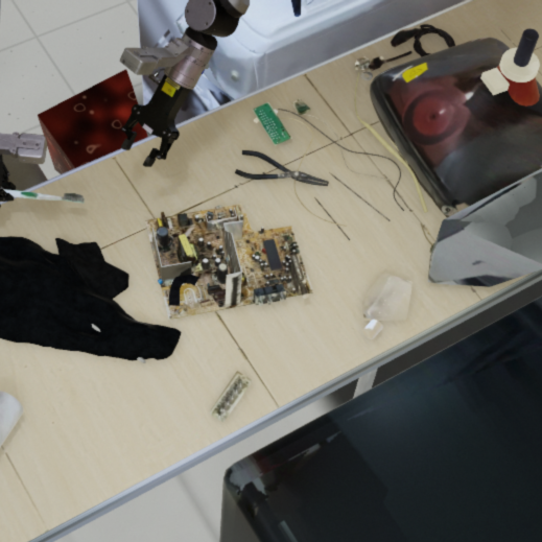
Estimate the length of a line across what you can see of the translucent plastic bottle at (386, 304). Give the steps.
True size ≈ 8.0 cm
Endpoints: (364, 297), (408, 312)
Size in pixels = √((408 - 364)² + (312 - 297)²) = 46 px
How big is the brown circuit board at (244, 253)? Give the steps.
True size ≈ 25.8 cm
Endpoints: (156, 267), (298, 246)
Size in pixels = √((298 - 156)² + (267 - 246)²) = 144 px
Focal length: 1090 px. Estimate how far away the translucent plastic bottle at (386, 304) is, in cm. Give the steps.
Distance from the camera = focal length · true size / size in pixels = 1090 · 8.0 / 46 = 189.6 cm
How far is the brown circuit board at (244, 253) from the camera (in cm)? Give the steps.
Distance from the camera = focal length · true size / size in pixels = 1090 · 25.8 / 144 = 195.3 cm
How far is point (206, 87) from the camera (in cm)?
256.1
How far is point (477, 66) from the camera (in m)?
2.00
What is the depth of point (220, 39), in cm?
230.0
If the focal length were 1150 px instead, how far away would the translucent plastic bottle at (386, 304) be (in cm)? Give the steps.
Distance from the camera = focal length · true size / size in pixels = 1150 · 8.0 / 46 = 200.0 cm
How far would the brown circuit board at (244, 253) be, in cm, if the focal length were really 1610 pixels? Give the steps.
Distance from the camera = focal length · true size / size in pixels = 1610 · 25.8 / 144 = 288.5 cm
